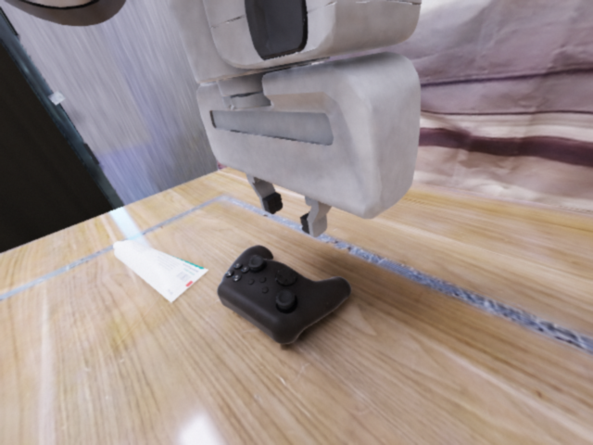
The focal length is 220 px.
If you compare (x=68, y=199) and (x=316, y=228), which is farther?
(x=68, y=199)

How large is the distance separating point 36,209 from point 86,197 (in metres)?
0.224

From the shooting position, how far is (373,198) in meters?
0.104

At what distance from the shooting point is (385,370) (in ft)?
0.636

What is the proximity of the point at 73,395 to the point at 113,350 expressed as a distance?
4.2cm

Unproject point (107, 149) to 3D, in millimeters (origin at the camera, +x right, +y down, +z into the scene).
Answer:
(-1238, -475, 1411)

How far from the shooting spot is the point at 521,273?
0.848 feet

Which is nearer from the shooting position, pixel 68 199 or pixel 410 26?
pixel 410 26

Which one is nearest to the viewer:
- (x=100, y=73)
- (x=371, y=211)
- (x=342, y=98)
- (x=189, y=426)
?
(x=342, y=98)

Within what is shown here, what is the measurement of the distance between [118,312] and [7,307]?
0.201 meters

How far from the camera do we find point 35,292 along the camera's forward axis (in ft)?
1.137

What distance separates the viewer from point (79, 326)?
279 mm

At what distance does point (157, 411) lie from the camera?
7.53 inches

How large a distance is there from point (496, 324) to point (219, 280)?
1.073 feet

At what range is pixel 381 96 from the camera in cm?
8.5

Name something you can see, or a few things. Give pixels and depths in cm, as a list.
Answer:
- white toothpaste tube [166,275]: 31.8 cm
- black game controller [262,301]: 21.9 cm

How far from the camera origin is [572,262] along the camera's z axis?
0.261m

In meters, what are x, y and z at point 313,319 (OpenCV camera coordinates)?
(0.017, 0.096, 0.214)
